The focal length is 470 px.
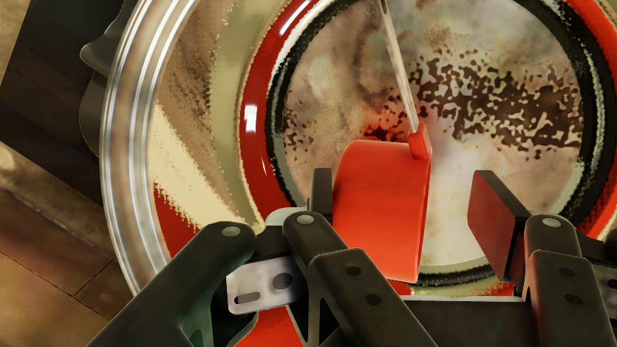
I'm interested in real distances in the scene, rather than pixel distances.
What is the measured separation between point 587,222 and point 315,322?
5.51 inches

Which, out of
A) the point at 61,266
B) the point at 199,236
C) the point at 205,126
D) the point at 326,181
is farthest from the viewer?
the point at 61,266

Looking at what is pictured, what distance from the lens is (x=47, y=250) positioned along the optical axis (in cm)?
31.5

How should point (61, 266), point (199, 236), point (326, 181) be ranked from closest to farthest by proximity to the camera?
point (199, 236) < point (326, 181) < point (61, 266)

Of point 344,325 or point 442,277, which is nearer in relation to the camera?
point 344,325

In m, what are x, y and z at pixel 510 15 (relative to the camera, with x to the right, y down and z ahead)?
(0.076, -0.059, 0.173)

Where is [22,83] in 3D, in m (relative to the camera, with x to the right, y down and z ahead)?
(-0.174, -0.055, 0.297)

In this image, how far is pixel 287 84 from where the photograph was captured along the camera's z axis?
19.9 centimetres

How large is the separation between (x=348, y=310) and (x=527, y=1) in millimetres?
142

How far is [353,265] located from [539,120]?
0.128 m

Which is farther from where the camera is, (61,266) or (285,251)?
(61,266)

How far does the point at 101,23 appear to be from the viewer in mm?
273

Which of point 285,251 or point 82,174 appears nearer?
point 285,251

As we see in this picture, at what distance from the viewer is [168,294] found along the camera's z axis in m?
0.095

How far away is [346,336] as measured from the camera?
0.084m

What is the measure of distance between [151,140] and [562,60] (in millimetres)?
150

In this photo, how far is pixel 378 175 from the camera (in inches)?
6.43

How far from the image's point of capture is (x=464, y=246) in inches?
8.24

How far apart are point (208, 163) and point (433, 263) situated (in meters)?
0.111

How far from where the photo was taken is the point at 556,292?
8.7cm

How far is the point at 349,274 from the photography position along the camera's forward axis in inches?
3.66

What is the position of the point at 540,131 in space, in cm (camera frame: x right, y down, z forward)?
(9.4, -1.7, 18.6)

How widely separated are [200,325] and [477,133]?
0.455ft
